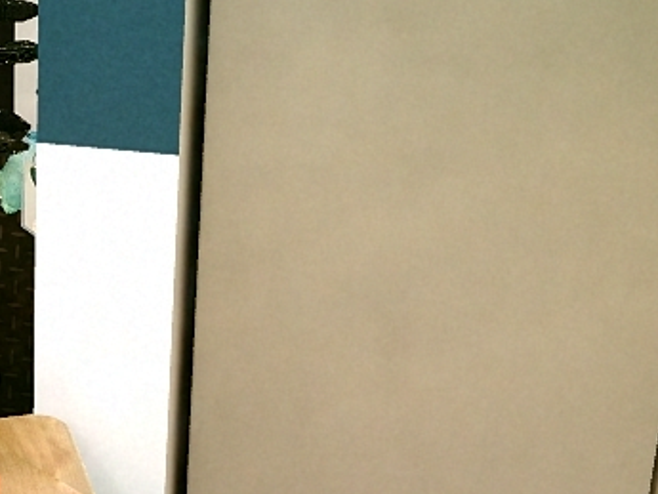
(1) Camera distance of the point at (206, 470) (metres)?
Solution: That's 2.91 m.
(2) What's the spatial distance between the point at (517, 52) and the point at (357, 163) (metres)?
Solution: It comes to 0.21 m.
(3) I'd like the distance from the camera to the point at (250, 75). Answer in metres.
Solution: The depth is 2.65 m.
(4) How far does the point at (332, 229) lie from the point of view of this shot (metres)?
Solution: Somewhere near 2.74 m.
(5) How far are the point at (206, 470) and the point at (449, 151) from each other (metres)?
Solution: That's roughly 0.49 m.
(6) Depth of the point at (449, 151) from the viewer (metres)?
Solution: That's 2.68 m.
